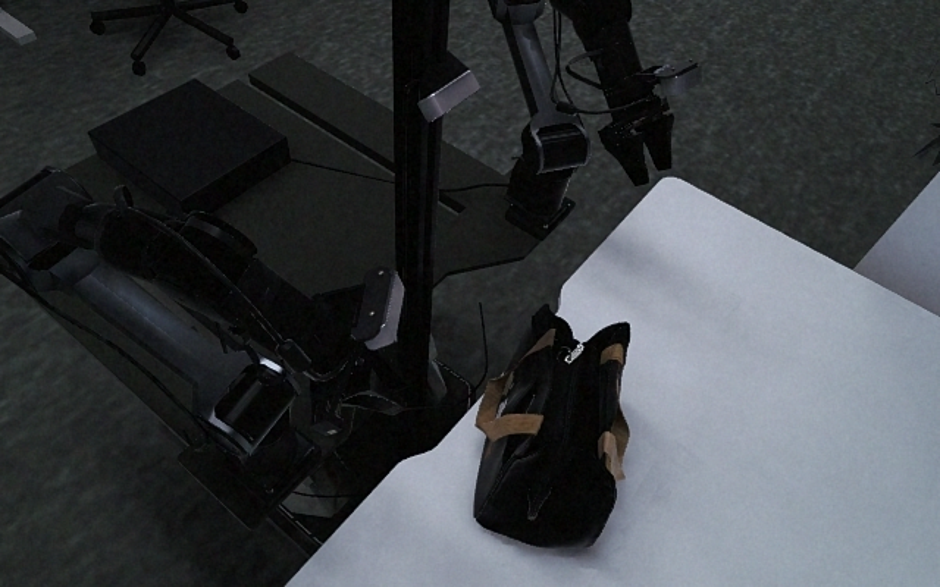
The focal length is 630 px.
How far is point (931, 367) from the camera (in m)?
1.027
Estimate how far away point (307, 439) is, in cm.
80.8
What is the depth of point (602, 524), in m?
0.732
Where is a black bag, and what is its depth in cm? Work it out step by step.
Pixel: (558, 485)
Endpoints: (540, 547), (563, 318)
Apparent size = √((563 - 540)² + (547 - 318)²) = 230 px
Actual size ≈ 28.6 cm
Depth = focal length · actual size / apparent size = 630 · 28.6 / 230 = 78.3 cm
